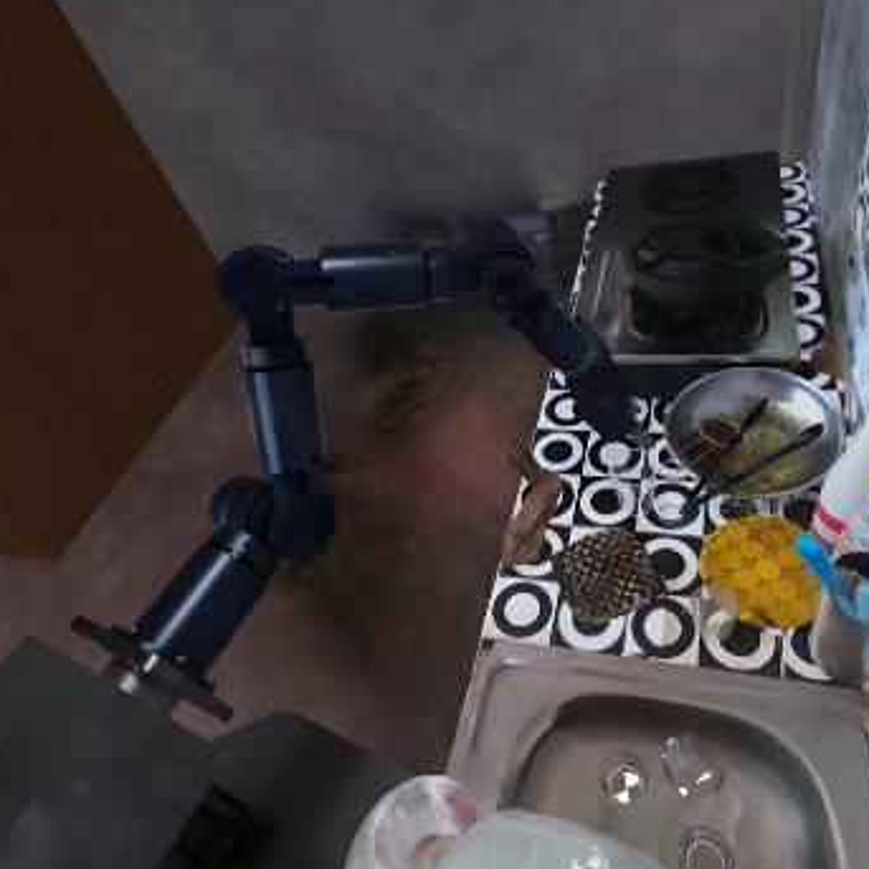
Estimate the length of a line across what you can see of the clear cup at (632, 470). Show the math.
Physical size: about 10.0 cm
Edge pixels: (632, 448), (632, 513)
Apparent size = 513 - 448 = 65 px
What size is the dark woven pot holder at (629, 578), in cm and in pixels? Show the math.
Physical size: about 14.0 cm
Edge pixels: (562, 596), (648, 553)
Apparent size = sqrt((648 - 562)^2 + (596 - 553)^2) = 96 px
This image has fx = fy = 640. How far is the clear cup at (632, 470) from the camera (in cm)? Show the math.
Depth = focal length * physical size / apparent size = 640 * 10.0 / 65 = 98.5 cm
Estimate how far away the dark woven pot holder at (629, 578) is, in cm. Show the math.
Depth = focal length * physical size / apparent size = 640 * 14.0 / 96 = 93.3 cm
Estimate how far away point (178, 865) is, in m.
1.087
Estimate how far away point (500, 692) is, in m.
0.856
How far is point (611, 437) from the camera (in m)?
0.777
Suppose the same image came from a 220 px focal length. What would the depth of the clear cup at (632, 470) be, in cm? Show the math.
Depth = focal length * physical size / apparent size = 220 * 10.0 / 65 = 33.8 cm
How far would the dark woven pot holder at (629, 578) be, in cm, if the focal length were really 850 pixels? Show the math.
Depth = focal length * physical size / apparent size = 850 * 14.0 / 96 = 124.0 cm
